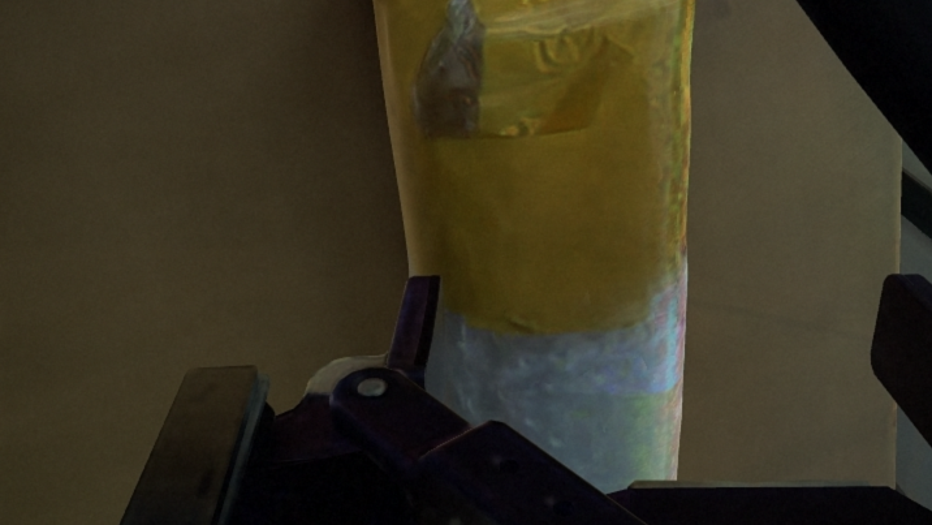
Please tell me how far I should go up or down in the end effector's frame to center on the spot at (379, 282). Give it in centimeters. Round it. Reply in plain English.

In the gripper's own frame, the vertical correction needed to align with the spot at (379, 282) is 3 cm down.

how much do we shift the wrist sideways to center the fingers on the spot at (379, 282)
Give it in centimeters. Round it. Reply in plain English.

The side offset from the fingertips to the spot at (379, 282) works out to 7 cm left.

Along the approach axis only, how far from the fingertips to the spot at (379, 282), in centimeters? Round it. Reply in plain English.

Measured along the approach axis, the fingertips are short of the spot at (379, 282) by 7 cm.

